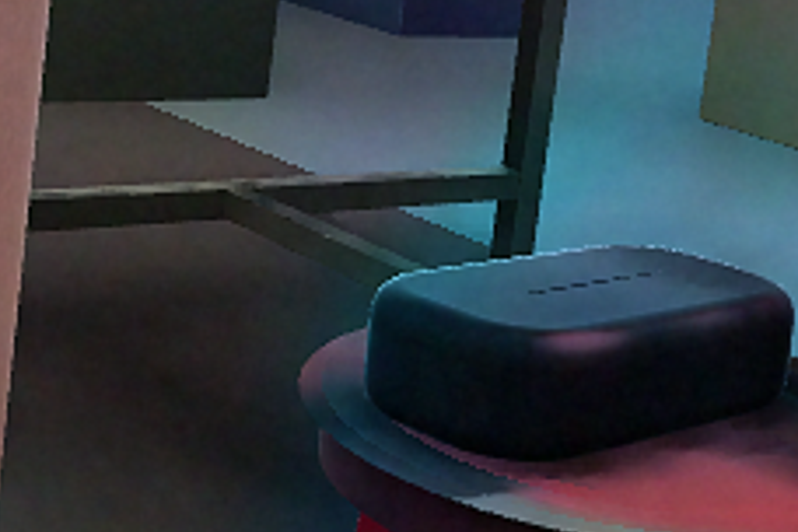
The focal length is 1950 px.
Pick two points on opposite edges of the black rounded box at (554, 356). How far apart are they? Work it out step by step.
Actual size ≈ 22.0 cm
Edge pixels: (364, 383), (794, 324)
Size in the image = sqrt((794 - 364)^2 + (383 - 324)^2) = 434 px
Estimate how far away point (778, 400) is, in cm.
101.0
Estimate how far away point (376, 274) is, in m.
2.219
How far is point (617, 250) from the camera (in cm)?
103.5
